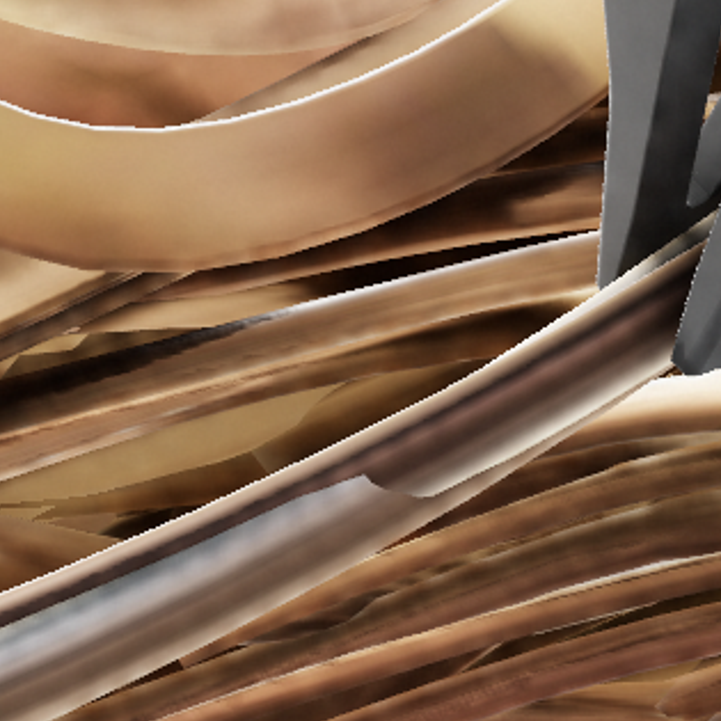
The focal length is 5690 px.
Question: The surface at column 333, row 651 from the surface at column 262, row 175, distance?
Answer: 65 millimeters

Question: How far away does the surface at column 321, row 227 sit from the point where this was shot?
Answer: 725 millimeters

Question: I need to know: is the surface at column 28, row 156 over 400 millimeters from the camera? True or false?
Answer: true

